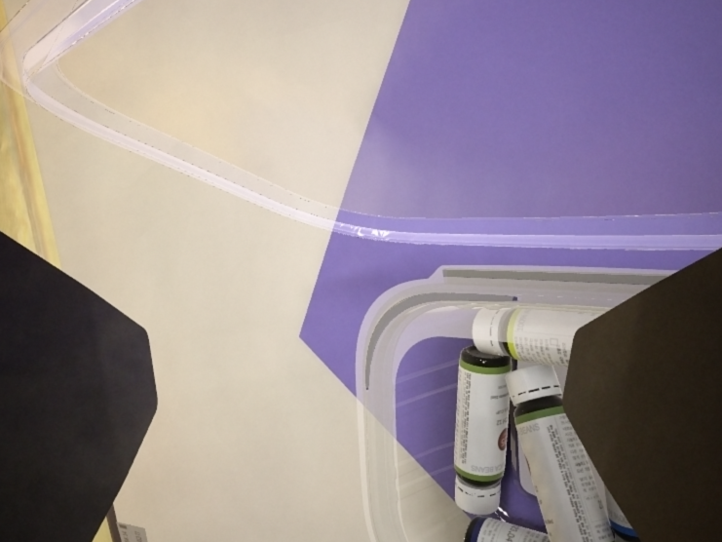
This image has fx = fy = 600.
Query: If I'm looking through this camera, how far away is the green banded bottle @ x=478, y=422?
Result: 27.7 cm
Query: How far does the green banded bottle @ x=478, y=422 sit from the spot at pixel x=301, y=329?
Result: 16.0 cm
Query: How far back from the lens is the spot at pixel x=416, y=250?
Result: 32.2 cm
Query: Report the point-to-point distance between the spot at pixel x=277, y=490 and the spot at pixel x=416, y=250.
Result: 23.9 cm
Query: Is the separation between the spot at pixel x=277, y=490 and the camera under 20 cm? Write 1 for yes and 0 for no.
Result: 0
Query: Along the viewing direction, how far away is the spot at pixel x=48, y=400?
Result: 4.9 cm
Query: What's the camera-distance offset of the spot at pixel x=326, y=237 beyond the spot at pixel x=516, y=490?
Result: 7.7 cm
